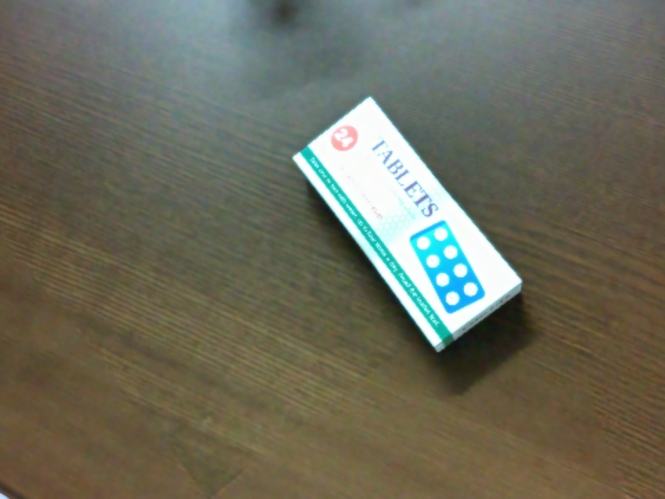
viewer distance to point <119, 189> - 45 centimeters.
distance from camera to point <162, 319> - 43 centimeters.
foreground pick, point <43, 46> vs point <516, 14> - Point <516, 14>.
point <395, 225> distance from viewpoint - 38 centimeters.
